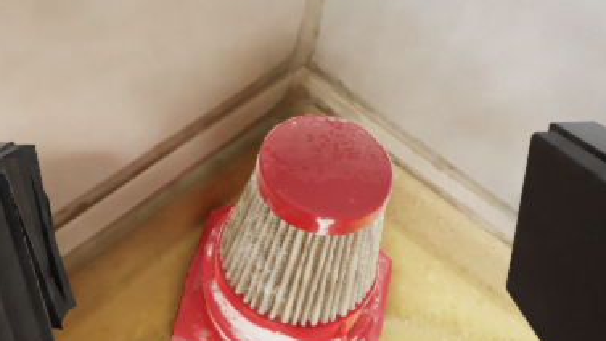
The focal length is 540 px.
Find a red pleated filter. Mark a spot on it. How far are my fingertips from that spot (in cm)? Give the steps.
Where the fingertips would meet: pixel (287, 224), depth ~ 8.4 cm
Red pleated filter: pixel (249, 304), depth ~ 21.9 cm
Ahead = object depth - fingertip depth = 21.9 - 8.4 = 13.5 cm
Right of the fingertips ~ -1.9 cm
Down from the fingertips ~ 2.8 cm
Total distance = sqrt(ahead**2 + right**2 + down**2) = sqrt(13.5**2 + (-1.9)**2 + 2.8**2) = 13.9 cm
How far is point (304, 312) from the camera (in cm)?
21.2
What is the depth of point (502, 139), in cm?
24.8
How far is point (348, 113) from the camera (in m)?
0.300
